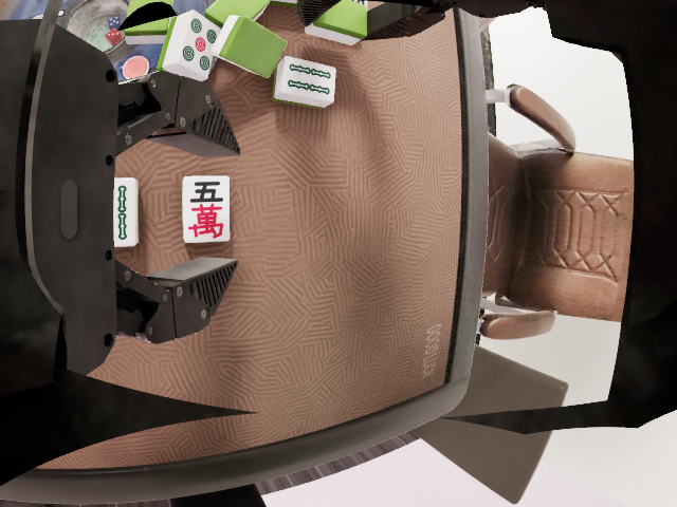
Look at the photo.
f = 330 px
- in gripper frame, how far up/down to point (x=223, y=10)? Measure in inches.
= 6.6 up
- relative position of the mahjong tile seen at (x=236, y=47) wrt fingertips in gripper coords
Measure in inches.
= 0.0 left, 4.8 up and 0.5 forward
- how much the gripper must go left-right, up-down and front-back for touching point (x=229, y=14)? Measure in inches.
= 0.6 left, 6.4 up and 0.9 forward
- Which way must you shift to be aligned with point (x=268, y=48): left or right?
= right
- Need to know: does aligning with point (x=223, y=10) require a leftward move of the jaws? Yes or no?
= yes
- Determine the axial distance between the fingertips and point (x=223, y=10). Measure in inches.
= 0.8
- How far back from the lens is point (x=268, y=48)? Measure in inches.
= 8.5
